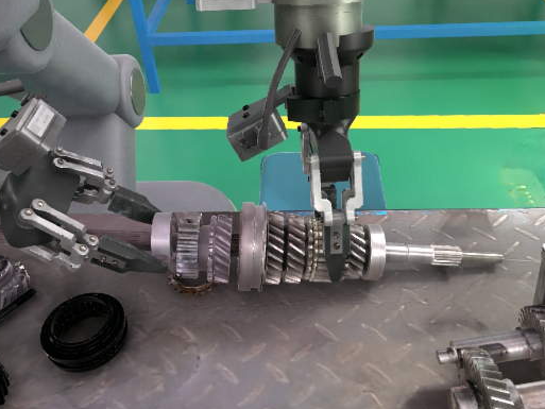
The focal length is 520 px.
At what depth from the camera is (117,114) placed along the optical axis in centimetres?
107.6

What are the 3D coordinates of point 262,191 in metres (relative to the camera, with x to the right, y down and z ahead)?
(-0.018, -0.025, 1.012)

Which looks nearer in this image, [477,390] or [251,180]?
[477,390]

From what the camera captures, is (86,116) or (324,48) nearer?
(324,48)

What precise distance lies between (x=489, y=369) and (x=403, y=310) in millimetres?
125

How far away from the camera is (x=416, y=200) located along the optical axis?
164.9 cm

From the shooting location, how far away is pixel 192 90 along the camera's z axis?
7.355ft

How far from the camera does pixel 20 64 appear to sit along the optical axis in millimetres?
674

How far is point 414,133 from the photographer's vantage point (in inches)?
75.77

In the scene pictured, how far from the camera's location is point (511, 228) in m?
0.518

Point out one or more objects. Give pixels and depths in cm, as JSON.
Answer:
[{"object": "black grooved sleeve", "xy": [86, 357], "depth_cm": 40.7}]

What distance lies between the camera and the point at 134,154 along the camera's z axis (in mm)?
1139

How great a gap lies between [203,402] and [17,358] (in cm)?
16.4

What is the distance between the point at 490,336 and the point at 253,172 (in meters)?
1.459

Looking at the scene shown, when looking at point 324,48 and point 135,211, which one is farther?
point 135,211

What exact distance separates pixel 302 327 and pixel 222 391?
8.5 centimetres

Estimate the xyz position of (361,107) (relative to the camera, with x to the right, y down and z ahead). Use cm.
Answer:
(35.3, -38.2, 207.4)

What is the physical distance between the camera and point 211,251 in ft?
1.424
